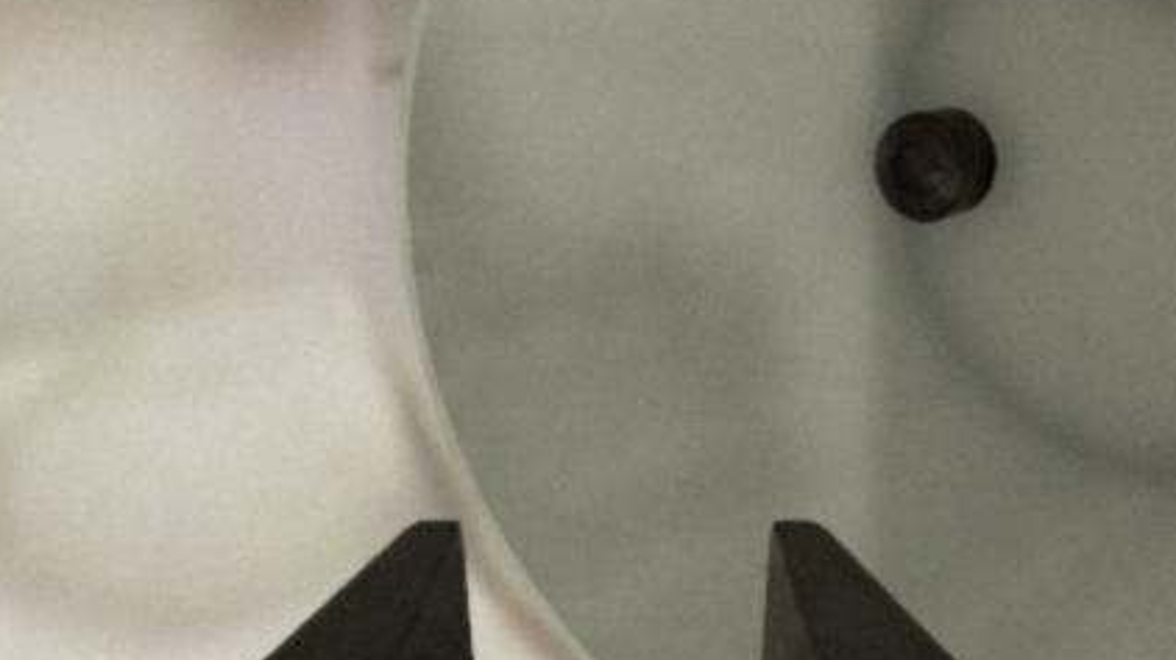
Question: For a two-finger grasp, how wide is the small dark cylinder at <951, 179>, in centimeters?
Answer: About 1.8 cm.

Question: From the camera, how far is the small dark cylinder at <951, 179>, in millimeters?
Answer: About 212 mm.

